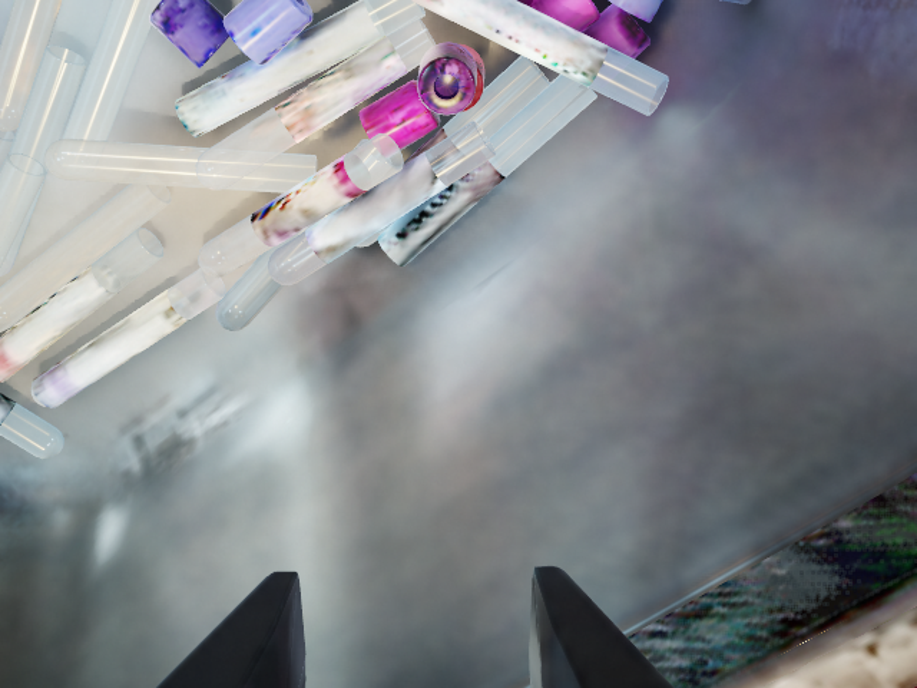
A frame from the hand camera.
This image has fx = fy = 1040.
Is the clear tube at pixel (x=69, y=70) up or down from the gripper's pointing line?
Up.

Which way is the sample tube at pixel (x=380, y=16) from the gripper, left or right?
Left.

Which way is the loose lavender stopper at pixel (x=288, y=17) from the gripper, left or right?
Left.

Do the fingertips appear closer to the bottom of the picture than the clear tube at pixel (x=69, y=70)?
Yes.

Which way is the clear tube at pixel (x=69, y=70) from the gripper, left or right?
Left.

